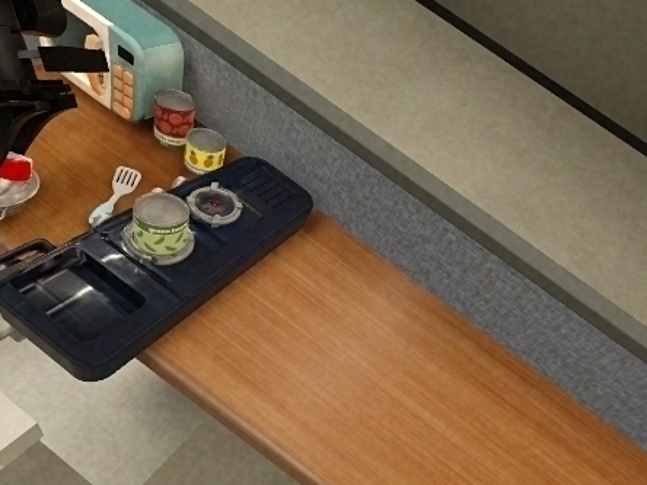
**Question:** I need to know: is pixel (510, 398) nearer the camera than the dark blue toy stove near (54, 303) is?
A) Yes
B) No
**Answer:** B

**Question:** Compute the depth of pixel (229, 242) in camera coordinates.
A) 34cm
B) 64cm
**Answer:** B

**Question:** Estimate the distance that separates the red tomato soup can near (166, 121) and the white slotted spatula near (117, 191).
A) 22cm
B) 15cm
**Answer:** B

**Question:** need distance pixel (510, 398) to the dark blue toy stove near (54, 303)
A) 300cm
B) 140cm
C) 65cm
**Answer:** C

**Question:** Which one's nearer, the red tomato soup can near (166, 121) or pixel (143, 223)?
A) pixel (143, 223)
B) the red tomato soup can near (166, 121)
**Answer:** A

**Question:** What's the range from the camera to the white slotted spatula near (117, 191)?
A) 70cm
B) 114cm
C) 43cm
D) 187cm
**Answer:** A

